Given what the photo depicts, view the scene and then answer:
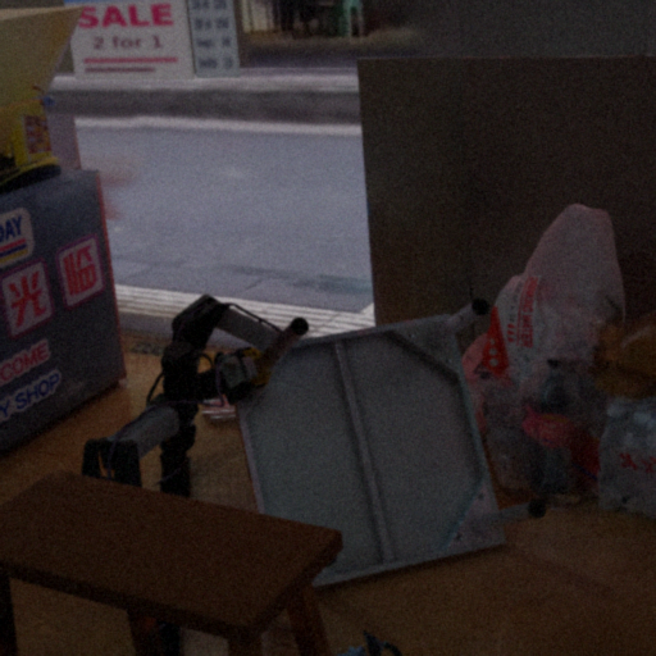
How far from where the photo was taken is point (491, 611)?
2.164 metres

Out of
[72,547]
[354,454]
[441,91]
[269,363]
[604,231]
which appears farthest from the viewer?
[441,91]

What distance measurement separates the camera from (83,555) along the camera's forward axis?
1511 mm

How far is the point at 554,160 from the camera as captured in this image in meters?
2.857

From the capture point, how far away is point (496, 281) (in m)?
3.051

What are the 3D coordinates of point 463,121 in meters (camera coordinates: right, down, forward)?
(0.354, -0.542, 2.957)

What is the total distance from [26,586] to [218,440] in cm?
73.0

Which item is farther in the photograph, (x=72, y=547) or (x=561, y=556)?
(x=561, y=556)

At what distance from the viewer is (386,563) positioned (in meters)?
2.303

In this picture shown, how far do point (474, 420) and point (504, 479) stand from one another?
0.909 feet

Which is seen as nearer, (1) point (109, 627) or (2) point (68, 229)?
(1) point (109, 627)

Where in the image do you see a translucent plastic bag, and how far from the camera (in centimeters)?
[501, 397], 259.5 centimeters

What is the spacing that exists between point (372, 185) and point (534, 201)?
0.479 m

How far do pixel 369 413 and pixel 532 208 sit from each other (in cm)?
85.1

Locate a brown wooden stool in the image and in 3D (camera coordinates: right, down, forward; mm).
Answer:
(178, 555), at (-197, 300, 1492)

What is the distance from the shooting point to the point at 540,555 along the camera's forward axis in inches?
91.90

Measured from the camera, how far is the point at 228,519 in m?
1.571

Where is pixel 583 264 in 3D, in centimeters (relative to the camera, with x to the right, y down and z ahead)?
(57.1, -14.2, 252.2)

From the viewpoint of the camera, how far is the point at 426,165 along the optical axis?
3.054 m
